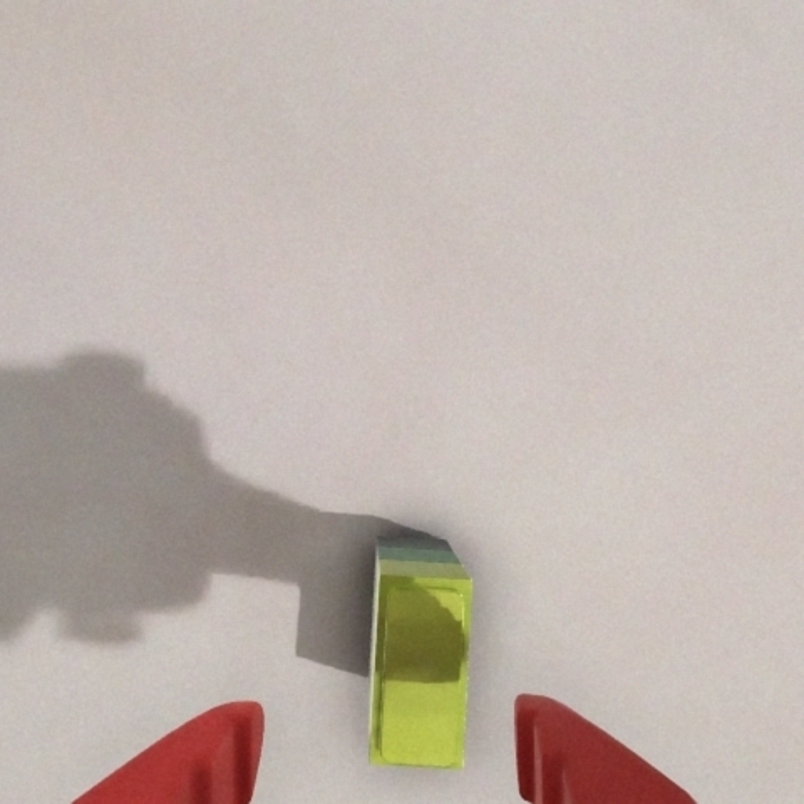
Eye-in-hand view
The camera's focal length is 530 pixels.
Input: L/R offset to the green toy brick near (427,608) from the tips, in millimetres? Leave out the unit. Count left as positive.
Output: -8
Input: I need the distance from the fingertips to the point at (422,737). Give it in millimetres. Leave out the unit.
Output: 19
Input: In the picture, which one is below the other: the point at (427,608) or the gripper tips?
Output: the gripper tips
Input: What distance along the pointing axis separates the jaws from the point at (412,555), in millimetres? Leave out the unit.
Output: 30
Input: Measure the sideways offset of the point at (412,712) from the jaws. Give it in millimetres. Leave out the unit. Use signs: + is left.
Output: -6
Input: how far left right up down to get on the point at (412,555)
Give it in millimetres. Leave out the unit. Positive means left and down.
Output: [-7, -15]
